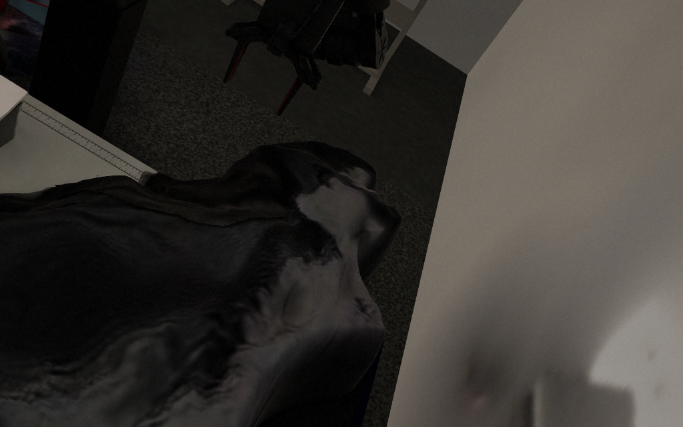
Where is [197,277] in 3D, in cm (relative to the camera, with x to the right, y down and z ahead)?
(-17.4, 7.8, 76.2)

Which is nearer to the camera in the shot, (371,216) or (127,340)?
(127,340)

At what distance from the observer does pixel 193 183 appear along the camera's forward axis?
1.021m

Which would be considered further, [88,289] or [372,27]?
[372,27]

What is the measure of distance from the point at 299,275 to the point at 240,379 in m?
0.198

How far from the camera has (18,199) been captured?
36.52 inches

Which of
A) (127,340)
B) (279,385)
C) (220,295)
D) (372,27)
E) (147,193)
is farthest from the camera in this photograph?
(372,27)

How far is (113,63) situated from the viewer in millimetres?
1510

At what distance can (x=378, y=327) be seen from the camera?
92.2cm

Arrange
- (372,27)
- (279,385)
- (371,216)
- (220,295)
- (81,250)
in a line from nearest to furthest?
(81,250) < (220,295) < (279,385) < (372,27) < (371,216)

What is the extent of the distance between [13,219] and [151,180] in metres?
0.381

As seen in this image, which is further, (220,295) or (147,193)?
(147,193)

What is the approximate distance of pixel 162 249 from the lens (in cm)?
77.2

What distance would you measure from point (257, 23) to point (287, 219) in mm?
287

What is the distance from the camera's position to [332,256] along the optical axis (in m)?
0.917

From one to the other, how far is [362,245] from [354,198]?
0.266 ft

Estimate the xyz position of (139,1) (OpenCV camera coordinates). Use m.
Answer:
(-0.464, -0.488, 1.451)

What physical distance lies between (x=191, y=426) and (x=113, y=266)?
7.93 inches

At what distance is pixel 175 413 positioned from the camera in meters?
0.630

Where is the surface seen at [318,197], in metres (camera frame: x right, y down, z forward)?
(-0.037, -0.026, 1.013)

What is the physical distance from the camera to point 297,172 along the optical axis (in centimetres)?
103.5

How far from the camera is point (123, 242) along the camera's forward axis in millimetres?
740

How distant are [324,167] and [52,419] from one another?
2.124 ft
